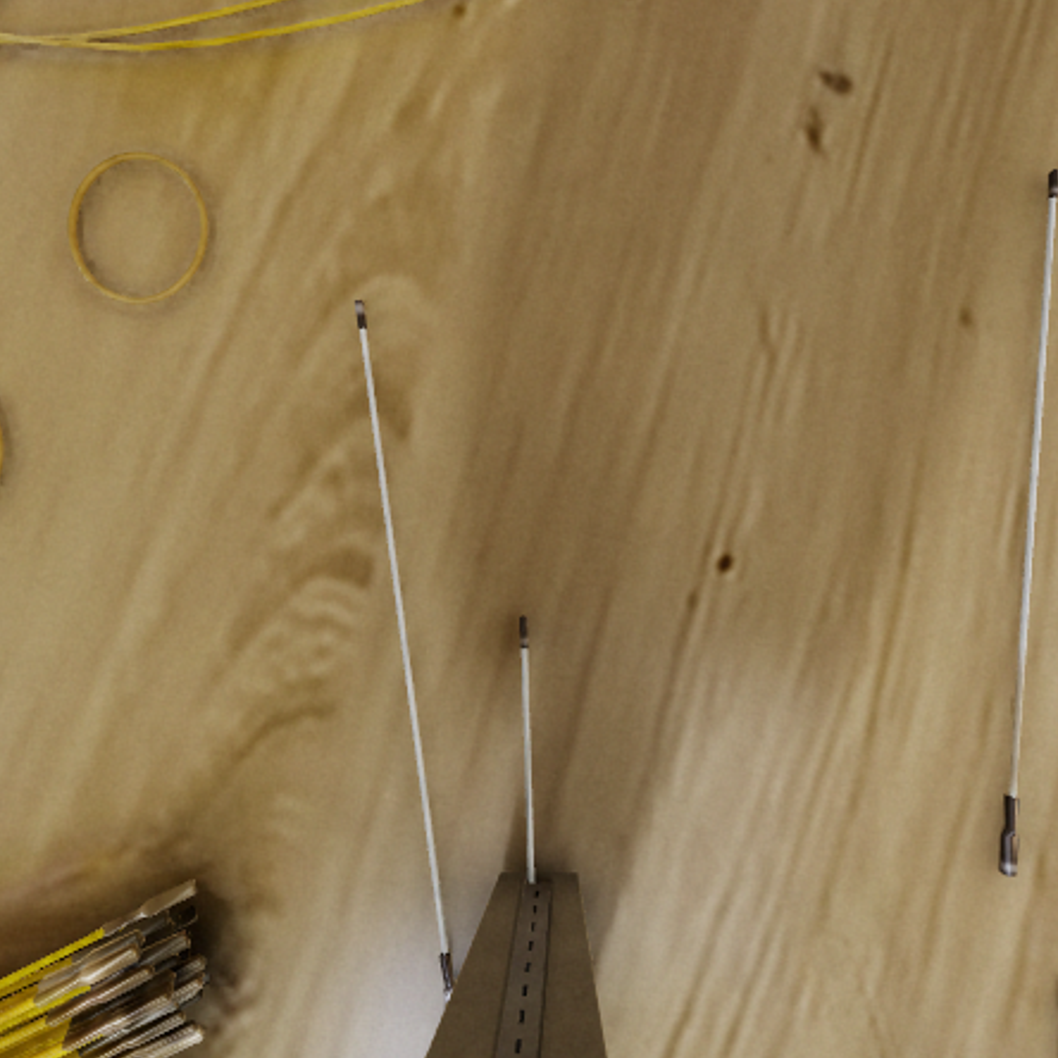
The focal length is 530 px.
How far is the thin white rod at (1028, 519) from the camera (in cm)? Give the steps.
True span ≈ 13.4 cm
Edges: (1007, 876), (1050, 171)
Span in pixels = √((1050 − 1007)² + (876 − 171)²) = 706 px
Depth = focal length × true span ÷ span in pixels = 530 × 13.4 ÷ 706 = 10.1 cm
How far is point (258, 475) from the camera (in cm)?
10.2
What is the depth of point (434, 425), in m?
0.103
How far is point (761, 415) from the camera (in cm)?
10.3
